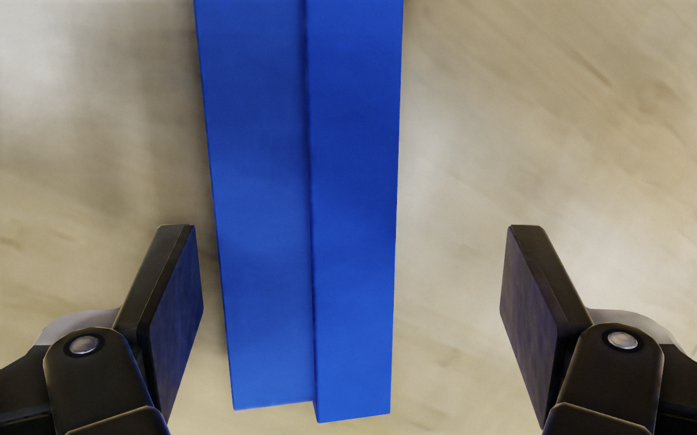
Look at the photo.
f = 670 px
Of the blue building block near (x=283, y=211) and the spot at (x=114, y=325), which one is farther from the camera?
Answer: The blue building block near (x=283, y=211)
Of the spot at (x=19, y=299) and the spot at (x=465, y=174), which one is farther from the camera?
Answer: The spot at (x=465, y=174)
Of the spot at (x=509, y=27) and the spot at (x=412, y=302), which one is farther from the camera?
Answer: The spot at (x=412, y=302)
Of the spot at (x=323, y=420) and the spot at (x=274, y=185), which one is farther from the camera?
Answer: The spot at (x=323, y=420)
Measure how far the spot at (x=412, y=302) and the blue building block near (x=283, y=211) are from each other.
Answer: 7.4 cm
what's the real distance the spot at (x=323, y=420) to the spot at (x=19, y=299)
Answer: 8.0 cm
